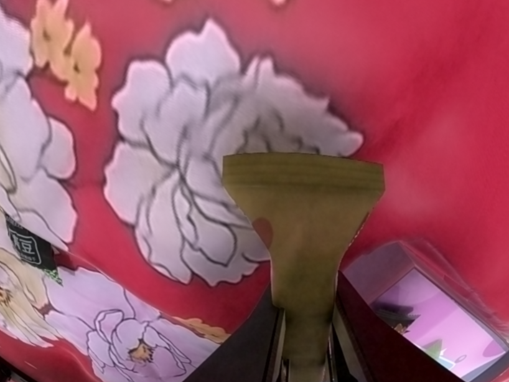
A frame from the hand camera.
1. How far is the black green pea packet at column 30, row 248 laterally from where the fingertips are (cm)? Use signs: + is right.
-15.5
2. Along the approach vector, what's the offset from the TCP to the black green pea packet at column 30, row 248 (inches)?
0.4
